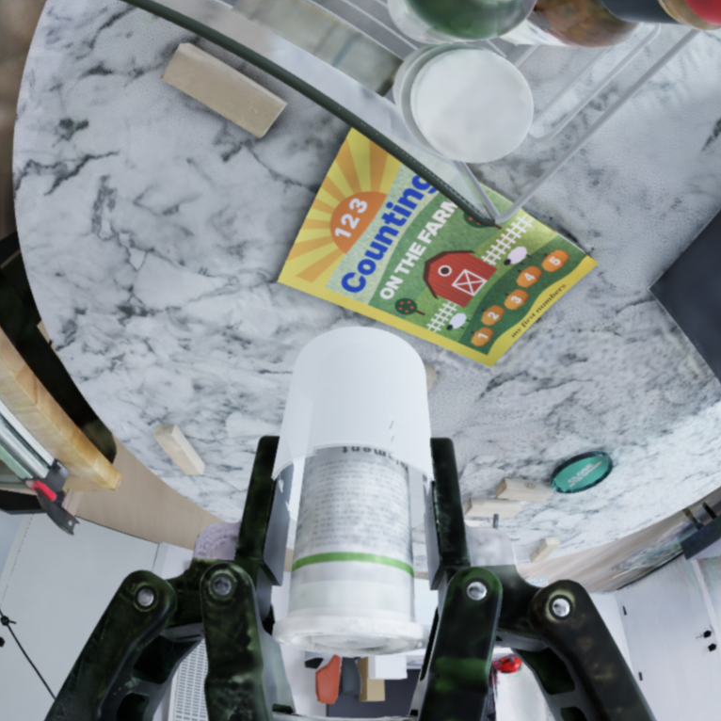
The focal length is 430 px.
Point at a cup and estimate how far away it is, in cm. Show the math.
Position in the image: (354, 396)
Edges: (282, 421), (430, 429)
Size in pixels = √((430 − 282)² + (429 − 421)²) = 148 px
Actual size ≈ 3.9 cm
Depth = focal length × actual size ÷ size in pixels = 430 × 3.9 ÷ 148 = 11.3 cm
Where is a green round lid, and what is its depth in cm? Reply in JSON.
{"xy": [565, 476], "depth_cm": 48.9}
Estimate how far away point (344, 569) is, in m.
0.080
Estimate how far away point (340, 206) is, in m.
0.250
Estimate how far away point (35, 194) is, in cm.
23.1
